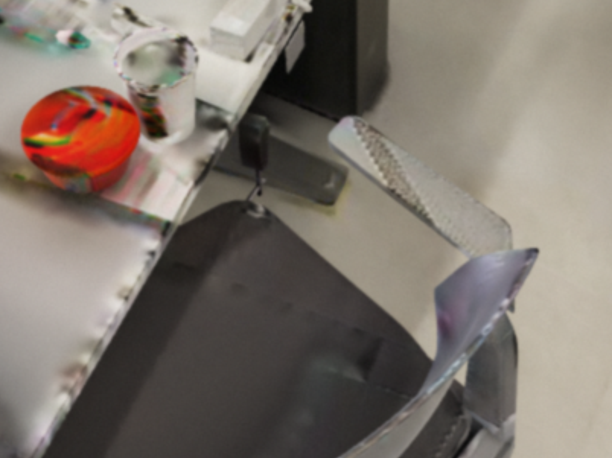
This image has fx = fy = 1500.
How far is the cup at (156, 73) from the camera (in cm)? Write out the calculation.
Physical size ~ 13.3 cm
Edges: (156, 27), (156, 142)
Apparent size = 142 - 27 = 115 px
Depth = focal length * physical size / apparent size = 1500 * 13.3 / 115 = 173.5 cm
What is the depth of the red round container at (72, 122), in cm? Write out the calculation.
Physical size ~ 12.7 cm
Edges: (45, 97), (123, 174)
Apparent size = sqrt((123 - 45)**2 + (174 - 97)**2) = 110 px
Depth = focal length * physical size / apparent size = 1500 * 12.7 / 110 = 173.2 cm
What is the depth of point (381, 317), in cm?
175.2
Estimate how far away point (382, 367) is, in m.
1.715
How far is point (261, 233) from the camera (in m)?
1.813
